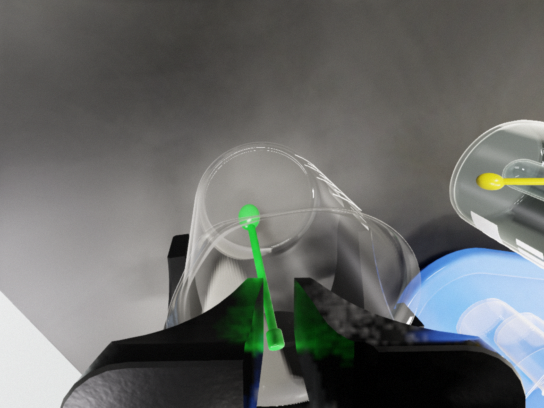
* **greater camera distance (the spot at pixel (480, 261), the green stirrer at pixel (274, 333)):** the spot at pixel (480, 261)
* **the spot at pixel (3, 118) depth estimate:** 5.1 inches
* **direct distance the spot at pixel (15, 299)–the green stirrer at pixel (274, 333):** 6.3 inches
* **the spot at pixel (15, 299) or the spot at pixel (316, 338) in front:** the spot at pixel (316, 338)
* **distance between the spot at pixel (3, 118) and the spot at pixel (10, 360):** 56.9 inches
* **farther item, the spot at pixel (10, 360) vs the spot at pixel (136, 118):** the spot at pixel (10, 360)
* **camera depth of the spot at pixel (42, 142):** 5.4 inches
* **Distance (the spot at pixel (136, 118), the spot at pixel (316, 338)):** 5.1 inches
